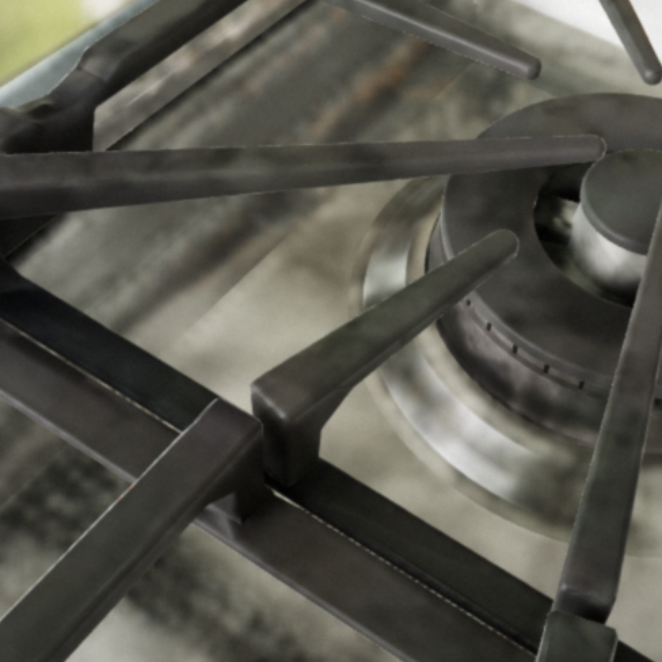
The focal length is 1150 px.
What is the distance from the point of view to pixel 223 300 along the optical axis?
342 mm

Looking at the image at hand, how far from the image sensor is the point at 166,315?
339mm

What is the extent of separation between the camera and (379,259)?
1.144 ft

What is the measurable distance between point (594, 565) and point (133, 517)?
8.3 centimetres

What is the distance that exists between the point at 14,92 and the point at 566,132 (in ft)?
0.509

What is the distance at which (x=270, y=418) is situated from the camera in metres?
0.234

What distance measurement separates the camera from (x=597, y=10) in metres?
0.410

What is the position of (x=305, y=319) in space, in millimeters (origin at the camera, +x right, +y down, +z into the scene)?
(-7, -4, 338)

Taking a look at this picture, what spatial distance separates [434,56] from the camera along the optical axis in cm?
41.6

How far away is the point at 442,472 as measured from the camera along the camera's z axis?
1.002 feet

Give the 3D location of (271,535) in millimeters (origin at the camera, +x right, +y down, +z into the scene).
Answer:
(-12, 41, 242)

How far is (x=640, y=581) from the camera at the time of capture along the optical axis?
0.286m

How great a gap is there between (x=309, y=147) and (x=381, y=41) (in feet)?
0.467

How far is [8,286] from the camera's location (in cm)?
28.7

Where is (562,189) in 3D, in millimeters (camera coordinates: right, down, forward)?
(69, -42, 335)
